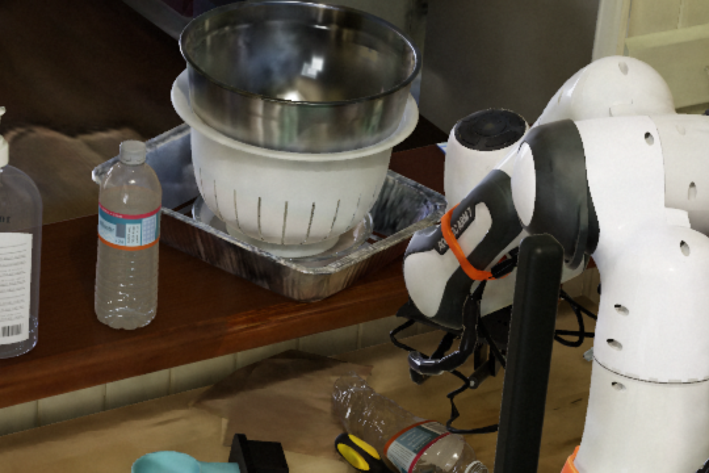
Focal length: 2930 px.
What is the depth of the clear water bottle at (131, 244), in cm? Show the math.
Real span: about 6.1 cm
Edges: (98, 243), (158, 246)
Span in the image = sqrt((158 - 98)^2 + (246 - 243)^2) = 60 px
Depth = focal length * real span / span in the image = 2930 * 6.1 / 60 = 297.9 cm
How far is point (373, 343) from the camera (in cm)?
341.2
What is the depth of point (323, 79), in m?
3.23
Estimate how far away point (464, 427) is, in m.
3.19
